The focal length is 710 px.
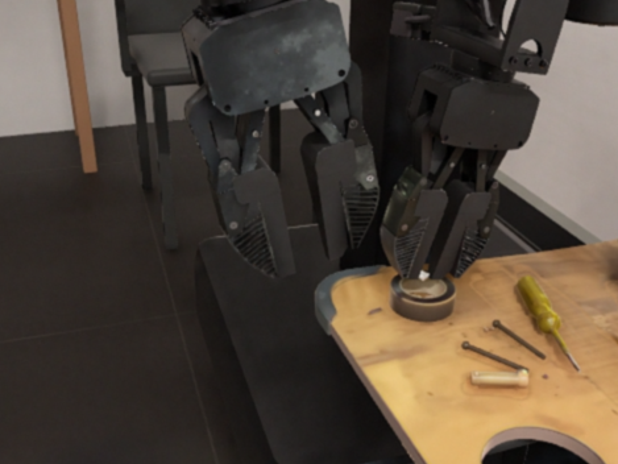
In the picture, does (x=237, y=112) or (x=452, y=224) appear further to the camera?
(x=452, y=224)

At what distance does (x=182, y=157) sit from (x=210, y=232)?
0.545m

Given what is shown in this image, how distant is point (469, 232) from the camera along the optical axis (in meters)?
0.588

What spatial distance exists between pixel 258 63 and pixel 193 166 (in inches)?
74.11

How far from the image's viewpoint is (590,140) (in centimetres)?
159.6

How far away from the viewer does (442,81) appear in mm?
520

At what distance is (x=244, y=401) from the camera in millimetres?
907

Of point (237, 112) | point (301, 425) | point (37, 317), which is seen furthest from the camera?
point (37, 317)

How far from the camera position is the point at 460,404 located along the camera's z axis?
1.661ft

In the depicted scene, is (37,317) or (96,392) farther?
(37,317)

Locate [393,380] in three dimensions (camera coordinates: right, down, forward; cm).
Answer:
(6.2, 11.0, 52.8)

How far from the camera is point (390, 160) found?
917mm

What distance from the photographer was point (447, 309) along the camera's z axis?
596mm

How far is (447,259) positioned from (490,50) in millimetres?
181

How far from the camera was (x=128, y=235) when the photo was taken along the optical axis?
1808mm

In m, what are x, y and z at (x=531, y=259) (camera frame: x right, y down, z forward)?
(0.217, 0.026, 0.695)

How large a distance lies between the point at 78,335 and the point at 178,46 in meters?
0.741
